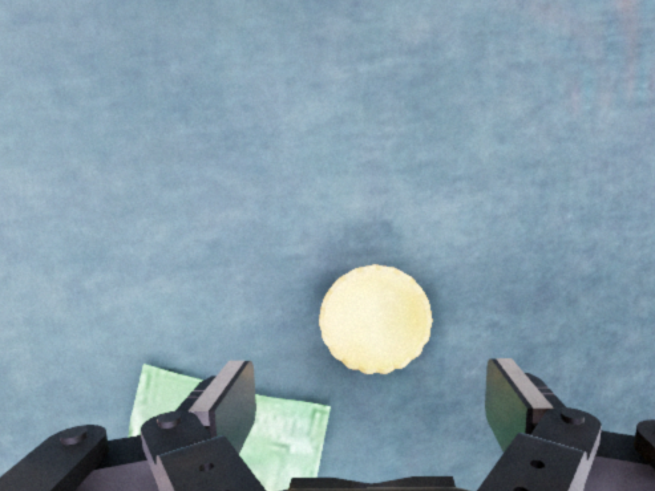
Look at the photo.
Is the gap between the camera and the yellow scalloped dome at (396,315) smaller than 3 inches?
No
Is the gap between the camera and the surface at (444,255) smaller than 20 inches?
Yes
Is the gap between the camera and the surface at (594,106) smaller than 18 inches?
Yes
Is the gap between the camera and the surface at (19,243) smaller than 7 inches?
No
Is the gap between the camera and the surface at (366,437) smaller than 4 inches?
No
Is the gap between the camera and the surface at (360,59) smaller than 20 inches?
Yes
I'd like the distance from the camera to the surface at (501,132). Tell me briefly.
The camera depth at the surface at (501,132) is 7.7 inches.
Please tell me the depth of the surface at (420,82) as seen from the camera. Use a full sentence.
Relative to the camera, the surface at (420,82) sits at a depth of 7.7 inches.
